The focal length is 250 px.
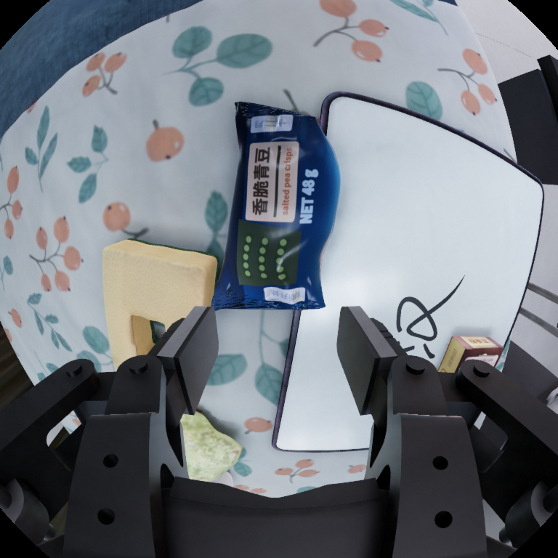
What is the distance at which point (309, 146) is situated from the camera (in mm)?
106

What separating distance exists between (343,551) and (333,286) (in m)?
0.14

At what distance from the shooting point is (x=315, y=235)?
11.7 centimetres

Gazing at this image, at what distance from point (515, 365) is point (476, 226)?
0.44 meters

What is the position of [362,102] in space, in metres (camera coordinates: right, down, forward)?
(0.051, -0.108, 0.120)

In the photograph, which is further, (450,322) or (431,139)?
(450,322)

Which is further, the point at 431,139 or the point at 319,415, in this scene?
the point at 319,415

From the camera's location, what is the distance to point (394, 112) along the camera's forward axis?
0.396ft

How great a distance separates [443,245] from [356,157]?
0.09m

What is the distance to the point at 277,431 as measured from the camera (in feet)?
0.65

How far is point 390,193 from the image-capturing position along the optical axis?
13.7 cm

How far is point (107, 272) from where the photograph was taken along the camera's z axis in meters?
0.12

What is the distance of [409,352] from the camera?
172mm

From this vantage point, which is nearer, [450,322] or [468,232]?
[468,232]

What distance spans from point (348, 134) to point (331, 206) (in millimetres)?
54

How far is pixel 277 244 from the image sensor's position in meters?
0.12

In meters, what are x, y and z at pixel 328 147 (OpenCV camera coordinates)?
(0.024, -0.064, 0.108)

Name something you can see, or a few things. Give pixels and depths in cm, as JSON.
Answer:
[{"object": "blue snack packet", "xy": [288, 205], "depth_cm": 11.4}]
